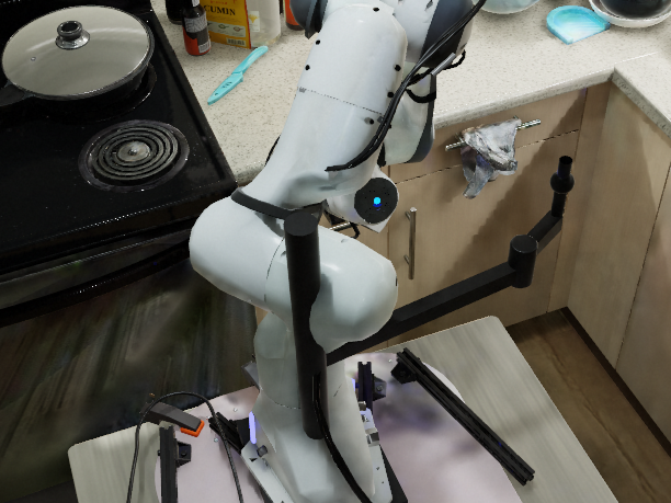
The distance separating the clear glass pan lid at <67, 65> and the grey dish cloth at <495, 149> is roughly 2.6 ft.
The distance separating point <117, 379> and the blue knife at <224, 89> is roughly 1.9 ft.
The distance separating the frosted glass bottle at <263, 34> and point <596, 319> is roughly 3.4 ft.
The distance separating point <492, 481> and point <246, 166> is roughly 2.4 ft.
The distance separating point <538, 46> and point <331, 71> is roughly 3.4 ft.
